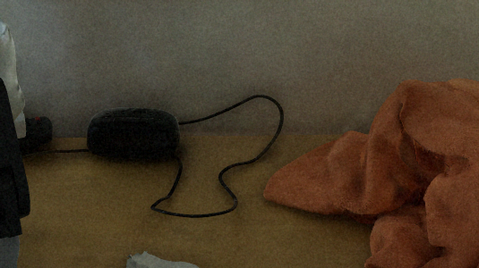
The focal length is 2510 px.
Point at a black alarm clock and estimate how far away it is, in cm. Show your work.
Location: (161, 129)
Endpoints: (87, 133), (179, 133)
Apparent size = 179 - 87 = 92 px
Actual size ≈ 10.7 cm
Distance = focal length · actual size / apparent size = 2510 · 10.7 / 92 = 291.9 cm
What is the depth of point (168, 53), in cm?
292.9
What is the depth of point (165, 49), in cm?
292.6
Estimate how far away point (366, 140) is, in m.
2.789
